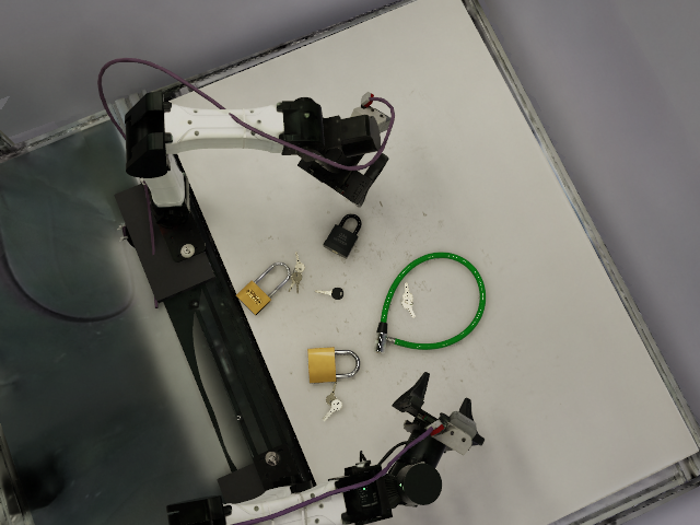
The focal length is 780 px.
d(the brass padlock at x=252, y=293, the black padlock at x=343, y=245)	21cm
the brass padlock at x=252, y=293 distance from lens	156cm
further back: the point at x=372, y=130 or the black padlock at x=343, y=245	the black padlock at x=343, y=245
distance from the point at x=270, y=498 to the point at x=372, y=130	62cm
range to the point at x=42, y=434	151cm
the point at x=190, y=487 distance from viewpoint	149cm
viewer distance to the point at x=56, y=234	160cm
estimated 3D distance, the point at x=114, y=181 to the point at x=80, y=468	58cm
